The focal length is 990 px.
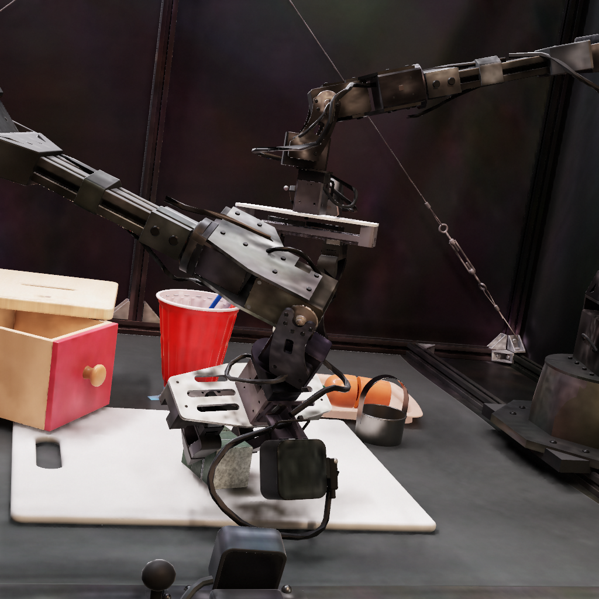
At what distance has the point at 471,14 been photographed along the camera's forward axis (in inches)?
57.33

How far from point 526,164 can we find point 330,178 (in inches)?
22.42

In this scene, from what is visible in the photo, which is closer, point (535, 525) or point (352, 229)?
point (535, 525)

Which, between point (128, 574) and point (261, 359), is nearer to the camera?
point (128, 574)

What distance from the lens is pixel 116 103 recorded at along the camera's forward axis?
135.0 centimetres

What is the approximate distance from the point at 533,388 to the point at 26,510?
0.864m

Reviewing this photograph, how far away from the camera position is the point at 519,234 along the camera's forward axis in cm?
155.7

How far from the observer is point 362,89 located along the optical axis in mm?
1011

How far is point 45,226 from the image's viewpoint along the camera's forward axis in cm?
136.1

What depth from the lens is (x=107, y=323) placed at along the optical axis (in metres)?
1.022

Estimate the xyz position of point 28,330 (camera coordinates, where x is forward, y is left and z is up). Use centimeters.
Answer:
(106.0, 29.0, -3.3)

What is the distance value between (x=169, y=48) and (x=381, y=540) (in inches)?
30.41

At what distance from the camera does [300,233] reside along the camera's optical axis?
1034 millimetres

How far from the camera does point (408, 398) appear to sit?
43.33 inches

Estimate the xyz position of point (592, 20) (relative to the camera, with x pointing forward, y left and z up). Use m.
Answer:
(1.457, -0.432, 0.411)

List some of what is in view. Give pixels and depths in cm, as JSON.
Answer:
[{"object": "dark metal container", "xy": [386, 422], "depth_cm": 107.4}, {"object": "light wooden box", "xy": [16, 283], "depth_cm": 107.9}]

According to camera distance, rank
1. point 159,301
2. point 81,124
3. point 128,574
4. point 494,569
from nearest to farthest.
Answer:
point 128,574 < point 494,569 < point 159,301 < point 81,124

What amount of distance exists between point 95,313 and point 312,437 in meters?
0.262
